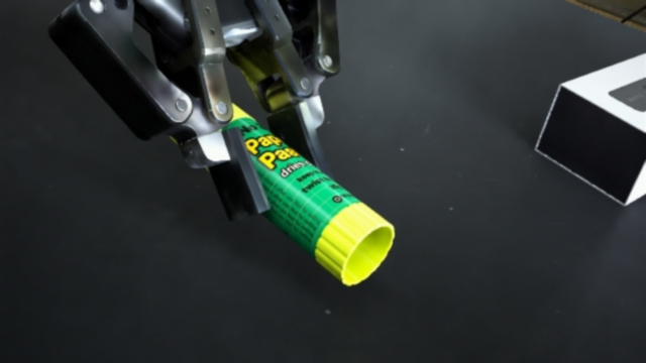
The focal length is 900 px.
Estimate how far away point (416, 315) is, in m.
0.394
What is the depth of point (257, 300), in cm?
38.2
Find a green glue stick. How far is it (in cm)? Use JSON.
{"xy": [335, 214], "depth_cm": 35.0}
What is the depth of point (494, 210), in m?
0.476
